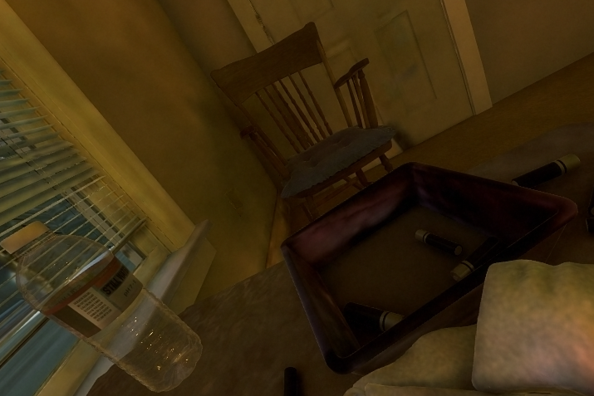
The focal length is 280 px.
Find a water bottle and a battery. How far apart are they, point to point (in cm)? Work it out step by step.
Water bottle: pixel (159, 346), depth ≈ 26.2 cm
Battery: pixel (485, 250), depth ≈ 20.8 cm
Difference across the image ≈ 28.5 cm
Depth difference = 26.2 - 20.8 = 5.4 cm
Distance = √(difference across the image² + depth difference²) = √(28.5² + 5.4²) = 29.0 cm
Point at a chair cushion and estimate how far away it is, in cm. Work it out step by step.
Location: (326, 158)
Edge pixels: (280, 182), (387, 125)
Span in pixels = √((387 - 280)² + (182 - 125)²) = 121 px
Physical span ≈ 48.5 cm
Depth = focal length × physical span / span in pixels = 280 × 48.5 / 121 = 112.2 cm
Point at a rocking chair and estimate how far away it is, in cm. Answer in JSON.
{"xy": [279, 57], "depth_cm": 129.4}
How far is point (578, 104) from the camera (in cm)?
134.4
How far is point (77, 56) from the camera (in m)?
0.76
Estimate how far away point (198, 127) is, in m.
1.27
